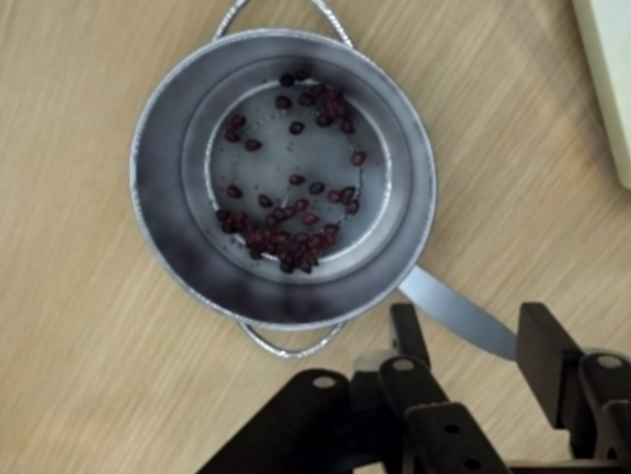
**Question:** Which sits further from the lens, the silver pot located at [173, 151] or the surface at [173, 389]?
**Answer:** surface at [173, 389]

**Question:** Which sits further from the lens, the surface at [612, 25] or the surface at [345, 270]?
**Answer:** surface at [345, 270]

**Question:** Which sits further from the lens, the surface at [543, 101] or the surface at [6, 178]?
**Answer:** surface at [6, 178]

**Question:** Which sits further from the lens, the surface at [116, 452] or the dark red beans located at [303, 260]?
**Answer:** surface at [116, 452]

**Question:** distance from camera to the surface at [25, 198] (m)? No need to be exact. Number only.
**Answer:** 0.29

